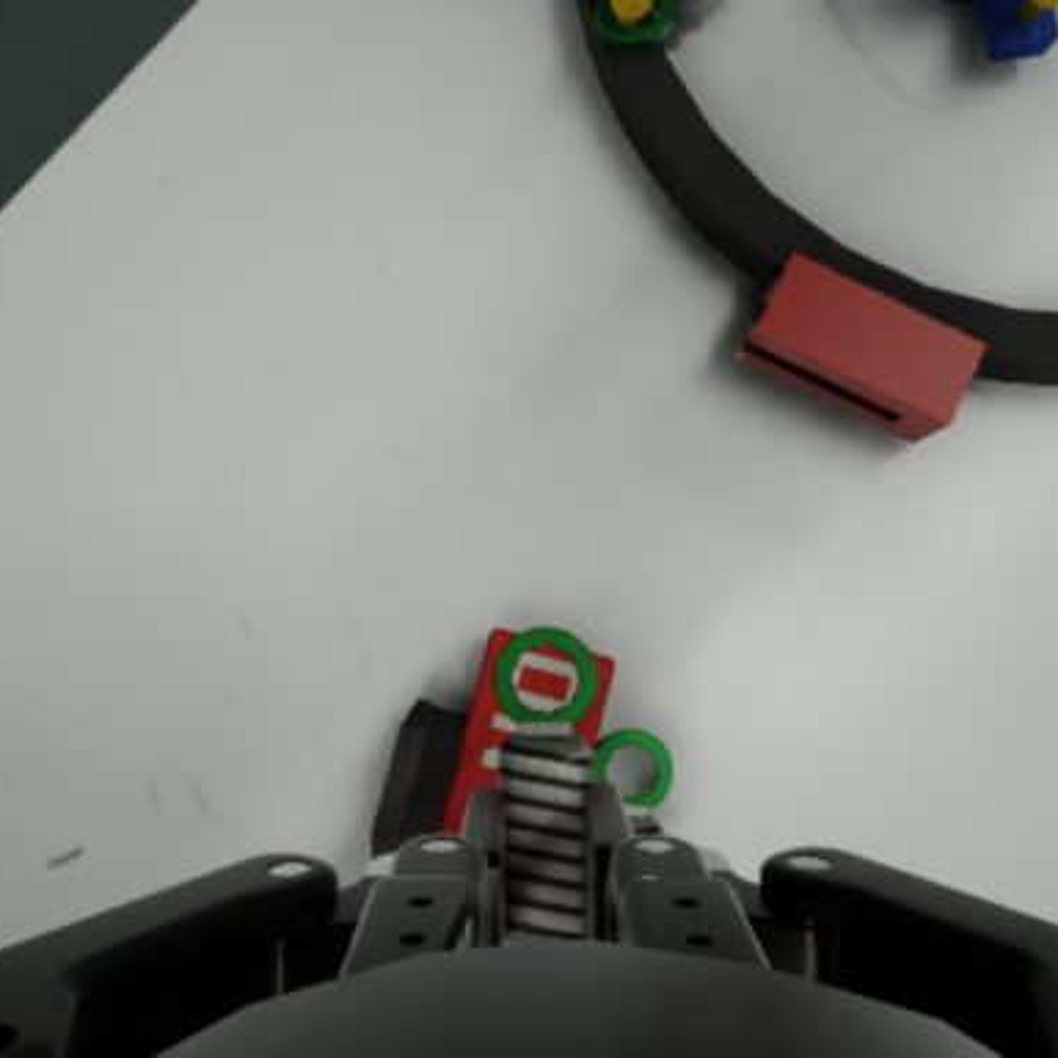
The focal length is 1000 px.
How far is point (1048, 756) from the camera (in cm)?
22.5
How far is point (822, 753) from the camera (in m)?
0.225
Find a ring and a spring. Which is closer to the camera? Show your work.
Ring: pixel (830, 351), depth ≈ 21.4 cm
Spring: pixel (546, 899), depth ≈ 16.3 cm
Compare the depths: 16.3 < 21.4
Closer: spring
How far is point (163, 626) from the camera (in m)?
0.228
